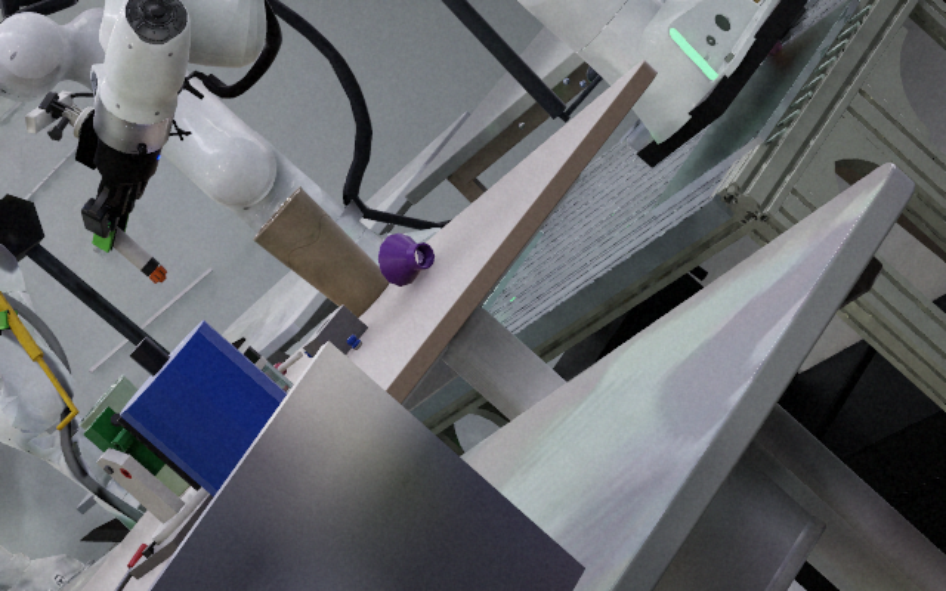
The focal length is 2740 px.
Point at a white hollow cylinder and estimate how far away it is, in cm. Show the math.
Location: (135, 256)
Edges: (115, 237), (154, 270)
Size in the image = sqrt((154 - 115)^2 + (270 - 237)^2) = 51 px
True size: about 6.0 cm
Distance from the camera = focal length * true size / size in the image = 2740 * 6.0 / 51 = 322.4 cm
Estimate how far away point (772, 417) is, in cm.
171.7
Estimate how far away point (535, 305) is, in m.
3.50
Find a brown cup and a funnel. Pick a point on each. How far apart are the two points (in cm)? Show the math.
Brown cup: at (320, 251), depth: about 333.5 cm
Funnel: at (399, 259), depth: about 311.4 cm
Offset across the image: about 10.4 cm
Depth offset = 333.5 - 311.4 = 22.1 cm
Straight-line distance = sqrt(offset across the image^2 + depth offset^2) = sqrt(10.4^2 + 22.1^2) = 24.4 cm
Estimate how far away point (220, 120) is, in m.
3.74
